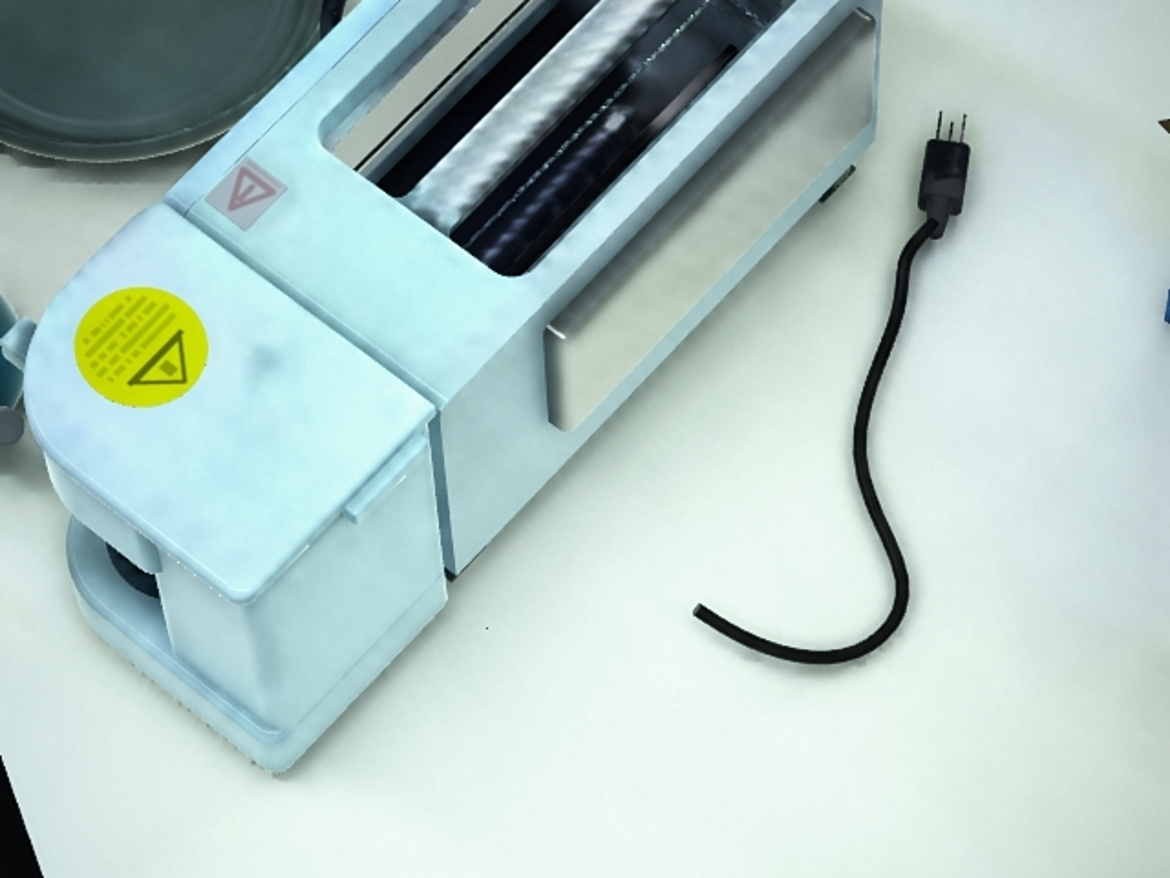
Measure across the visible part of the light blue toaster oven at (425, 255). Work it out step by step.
True size ≈ 24.0 cm
Edge pixels: (261, 99), (602, 424)
Size in the image = √((602 - 261)² + (424 - 99)²) = 471 px
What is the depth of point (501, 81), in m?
2.43
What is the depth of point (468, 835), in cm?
228.4
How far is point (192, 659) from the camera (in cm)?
226.9
